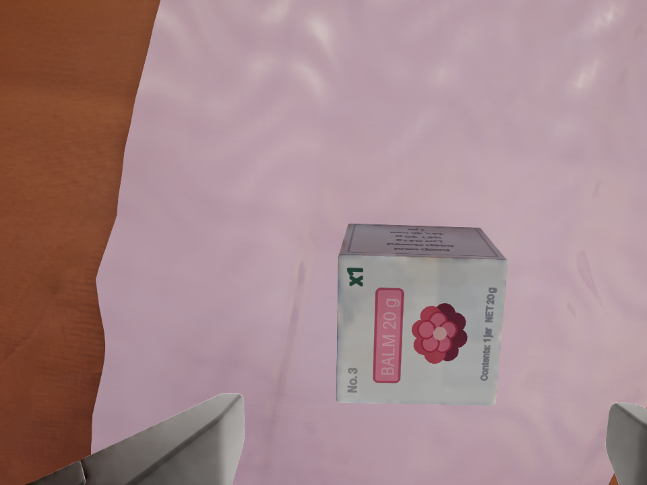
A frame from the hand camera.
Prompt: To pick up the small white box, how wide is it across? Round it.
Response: Maybe 4 centimetres.

